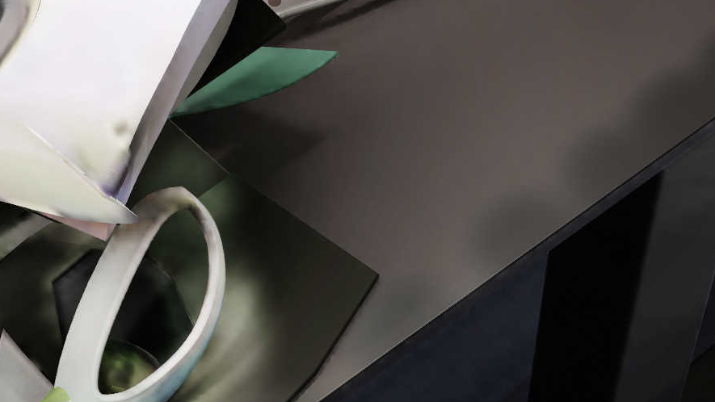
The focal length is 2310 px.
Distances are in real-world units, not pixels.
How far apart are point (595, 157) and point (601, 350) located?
41.6 cm

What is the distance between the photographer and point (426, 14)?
3.426 feet

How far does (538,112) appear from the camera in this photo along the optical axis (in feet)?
3.34

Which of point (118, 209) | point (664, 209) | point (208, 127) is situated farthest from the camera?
point (664, 209)

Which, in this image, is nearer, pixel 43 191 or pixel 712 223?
pixel 43 191

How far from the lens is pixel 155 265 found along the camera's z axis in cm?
98.0

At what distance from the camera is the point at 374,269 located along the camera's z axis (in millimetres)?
979

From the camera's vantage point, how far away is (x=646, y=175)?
101.4 cm

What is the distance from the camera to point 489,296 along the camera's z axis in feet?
6.32

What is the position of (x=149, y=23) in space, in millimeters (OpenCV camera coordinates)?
(-69, -59, 770)

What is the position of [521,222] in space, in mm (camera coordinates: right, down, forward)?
(70, 9, 990)

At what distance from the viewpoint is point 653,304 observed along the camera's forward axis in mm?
1357

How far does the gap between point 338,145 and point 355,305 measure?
82 millimetres

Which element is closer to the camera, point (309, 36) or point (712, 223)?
point (309, 36)

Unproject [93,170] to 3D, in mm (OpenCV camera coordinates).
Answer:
(-89, -10, 778)

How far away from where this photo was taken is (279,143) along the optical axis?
1.01m

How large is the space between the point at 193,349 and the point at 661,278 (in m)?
0.48

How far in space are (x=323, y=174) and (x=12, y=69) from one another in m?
0.23

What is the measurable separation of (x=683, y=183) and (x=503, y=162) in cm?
26.0

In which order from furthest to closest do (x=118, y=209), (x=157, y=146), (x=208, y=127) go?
(x=208, y=127)
(x=157, y=146)
(x=118, y=209)

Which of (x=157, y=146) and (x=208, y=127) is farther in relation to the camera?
(x=208, y=127)

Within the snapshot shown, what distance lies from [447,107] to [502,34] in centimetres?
4.7

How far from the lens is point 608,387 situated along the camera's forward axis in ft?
4.70
